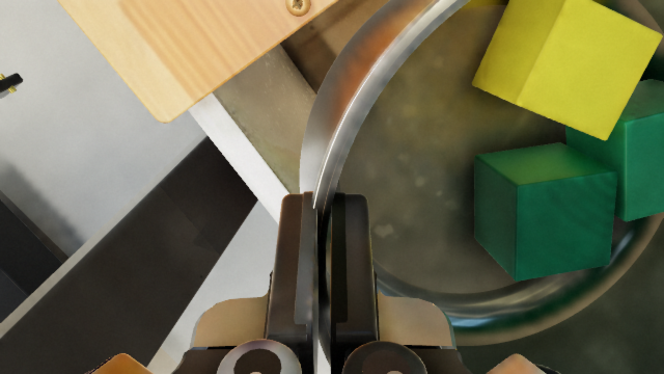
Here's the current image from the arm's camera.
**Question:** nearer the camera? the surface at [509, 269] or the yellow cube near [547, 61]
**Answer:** yellow cube near [547, 61]

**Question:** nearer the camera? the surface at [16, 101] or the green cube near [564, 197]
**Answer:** green cube near [564, 197]

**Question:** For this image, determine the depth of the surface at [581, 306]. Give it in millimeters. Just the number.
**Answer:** 193

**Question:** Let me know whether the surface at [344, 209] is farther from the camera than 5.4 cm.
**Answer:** yes

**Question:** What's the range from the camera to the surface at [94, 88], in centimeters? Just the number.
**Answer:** 87.0

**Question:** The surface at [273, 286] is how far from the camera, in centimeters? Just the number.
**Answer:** 9.4

